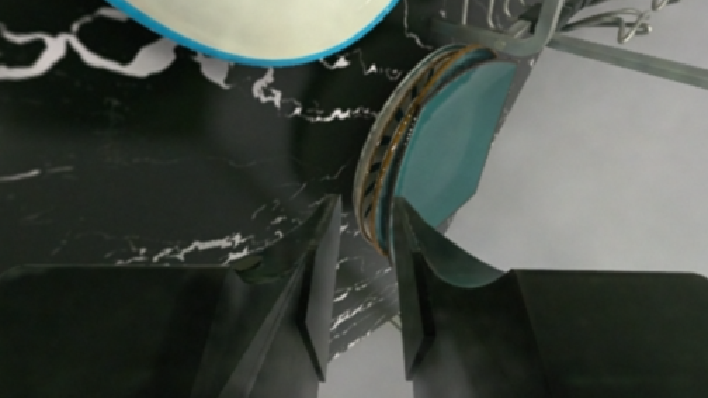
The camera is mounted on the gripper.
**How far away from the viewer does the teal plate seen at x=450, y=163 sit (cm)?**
35

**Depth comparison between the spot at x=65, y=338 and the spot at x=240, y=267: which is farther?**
spot at x=240, y=267

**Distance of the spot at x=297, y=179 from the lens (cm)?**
25

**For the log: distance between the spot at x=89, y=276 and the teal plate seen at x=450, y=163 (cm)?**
34

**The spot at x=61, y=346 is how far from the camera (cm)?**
3

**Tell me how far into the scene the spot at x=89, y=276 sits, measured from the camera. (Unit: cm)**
3

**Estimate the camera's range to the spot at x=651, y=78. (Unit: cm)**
42

